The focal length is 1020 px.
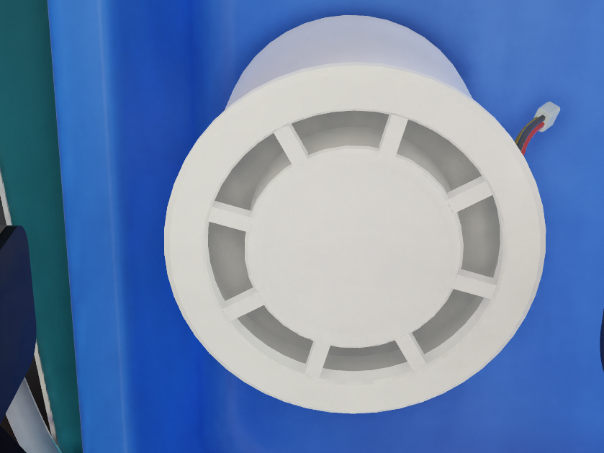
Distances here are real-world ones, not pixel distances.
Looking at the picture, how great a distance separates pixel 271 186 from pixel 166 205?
0.169 ft

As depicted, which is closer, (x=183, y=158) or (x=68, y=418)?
(x=183, y=158)

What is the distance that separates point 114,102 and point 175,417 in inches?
2.92

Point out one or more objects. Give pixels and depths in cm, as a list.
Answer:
- white cylindrical component (386, 274): 15.3 cm

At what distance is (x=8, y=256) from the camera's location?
138 millimetres

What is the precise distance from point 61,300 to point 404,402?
93 mm

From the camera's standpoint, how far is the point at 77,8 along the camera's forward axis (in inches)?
6.55

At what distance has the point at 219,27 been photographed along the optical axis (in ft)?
0.641

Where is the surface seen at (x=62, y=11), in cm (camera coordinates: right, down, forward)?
(-3.9, -3.5, 16.7)

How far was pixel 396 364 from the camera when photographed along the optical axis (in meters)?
0.166

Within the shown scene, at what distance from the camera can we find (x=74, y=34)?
0.552 ft

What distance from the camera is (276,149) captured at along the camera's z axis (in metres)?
0.157

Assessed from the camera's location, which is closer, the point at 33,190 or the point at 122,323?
the point at 122,323

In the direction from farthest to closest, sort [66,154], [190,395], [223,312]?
[190,395] → [66,154] → [223,312]

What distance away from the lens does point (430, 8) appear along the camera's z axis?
0.629ft

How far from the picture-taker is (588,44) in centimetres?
19.3

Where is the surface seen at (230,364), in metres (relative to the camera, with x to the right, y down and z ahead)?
(-0.011, 0.022, 0.159)

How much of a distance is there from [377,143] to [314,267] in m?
0.021
